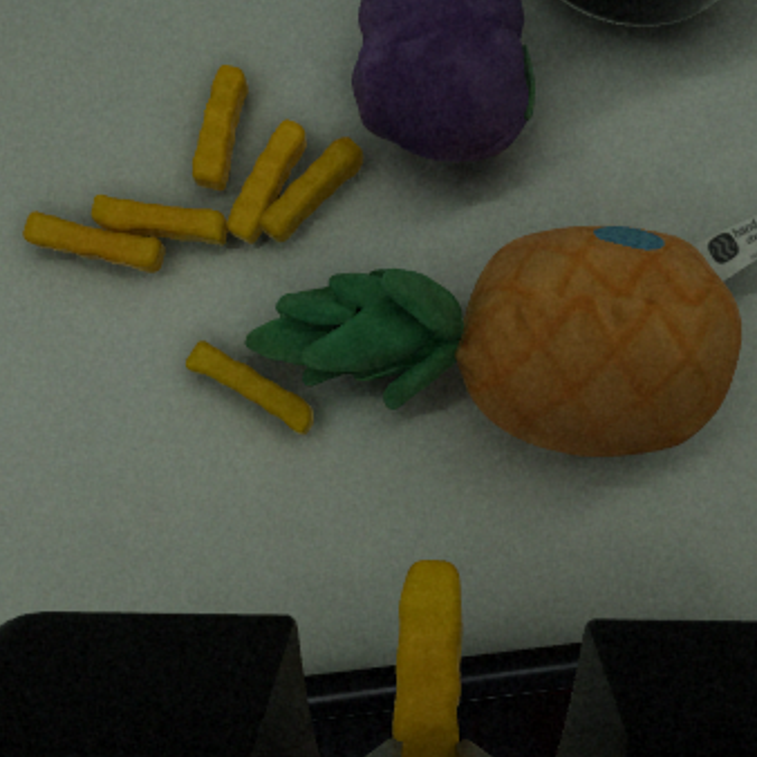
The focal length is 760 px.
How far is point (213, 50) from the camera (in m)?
0.327
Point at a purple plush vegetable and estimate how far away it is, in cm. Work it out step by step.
Location: (460, 36)
Edge pixels: (360, 48), (528, 48)
Apparent span = 528 − 360 = 168 px
Physical span ≈ 6.5 cm
Distance from the camera = focal length × physical span / apparent span = 760 × 6.5 / 168 = 29.4 cm
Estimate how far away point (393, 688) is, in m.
0.261
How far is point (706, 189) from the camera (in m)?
0.334
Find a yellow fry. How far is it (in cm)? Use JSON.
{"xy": [428, 619], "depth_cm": 15.5}
